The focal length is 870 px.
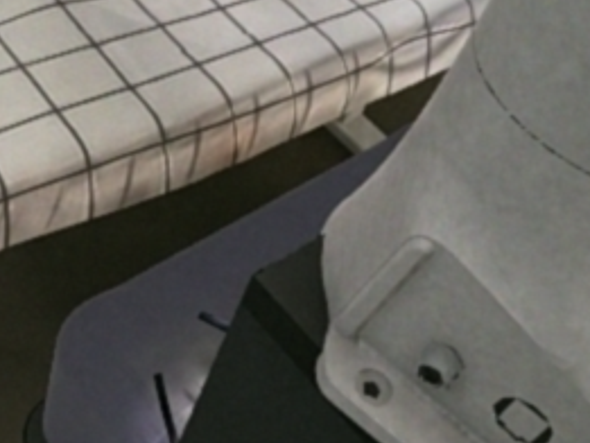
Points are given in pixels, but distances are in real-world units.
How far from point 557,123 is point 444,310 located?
0.092 m

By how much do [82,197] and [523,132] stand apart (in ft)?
0.794

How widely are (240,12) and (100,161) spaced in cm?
15.8

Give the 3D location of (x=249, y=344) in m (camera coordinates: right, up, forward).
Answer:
(-0.024, -0.062, 0.451)

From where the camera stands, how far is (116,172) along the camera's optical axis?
0.457 meters

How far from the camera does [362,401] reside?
1.208ft

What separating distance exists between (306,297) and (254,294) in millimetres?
24

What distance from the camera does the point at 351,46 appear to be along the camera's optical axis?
0.559 meters

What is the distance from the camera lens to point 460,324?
1.126 feet

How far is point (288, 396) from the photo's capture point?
0.445m

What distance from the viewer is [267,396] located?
45.9 cm

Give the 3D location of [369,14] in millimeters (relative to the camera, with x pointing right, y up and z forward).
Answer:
(51, 141, 583)

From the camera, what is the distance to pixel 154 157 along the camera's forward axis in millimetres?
471

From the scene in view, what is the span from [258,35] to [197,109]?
8.2cm

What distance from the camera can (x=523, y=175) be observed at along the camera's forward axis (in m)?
0.305

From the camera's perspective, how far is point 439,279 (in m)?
0.337

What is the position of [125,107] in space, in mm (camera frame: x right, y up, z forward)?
(-92, 62, 465)
